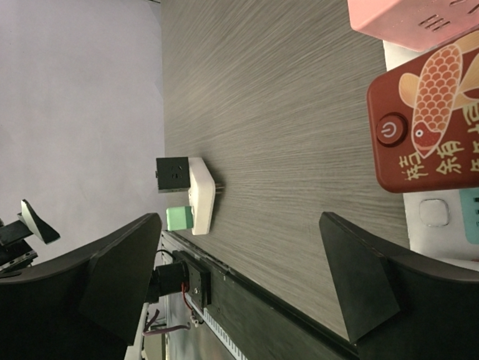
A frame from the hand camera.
gripper advance to level with the white power strip seen at <199, 197> (centimetres) ... 19.3
gripper advance to level with the green plug seen at <179, 222> (centimetres) ... 18.6
gripper advance to level with the spot at <366, 81> (centimetres) ... 13.3
